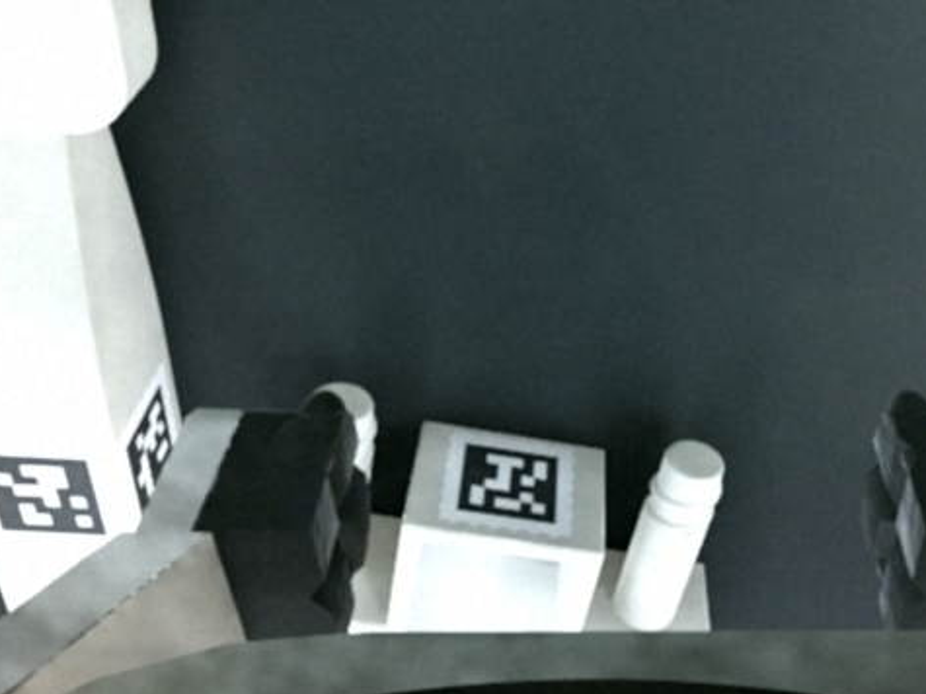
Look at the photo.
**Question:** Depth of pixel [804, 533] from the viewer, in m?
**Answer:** Its depth is about 0.257 m.

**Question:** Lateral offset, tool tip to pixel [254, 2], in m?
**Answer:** Should be 0.059 m to the left.

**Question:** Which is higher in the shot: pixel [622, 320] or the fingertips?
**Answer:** Pixel [622, 320] is higher in the shot.

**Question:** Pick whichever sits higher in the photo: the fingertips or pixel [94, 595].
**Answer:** The fingertips are higher in the photo.

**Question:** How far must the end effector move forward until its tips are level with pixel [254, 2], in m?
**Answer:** Something like 0.099 m.

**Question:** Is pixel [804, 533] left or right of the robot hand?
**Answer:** Right, judging by the image.

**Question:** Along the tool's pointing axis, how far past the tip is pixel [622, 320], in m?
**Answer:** Around 0.097 m to go.

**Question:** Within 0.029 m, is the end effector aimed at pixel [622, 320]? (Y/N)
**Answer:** N

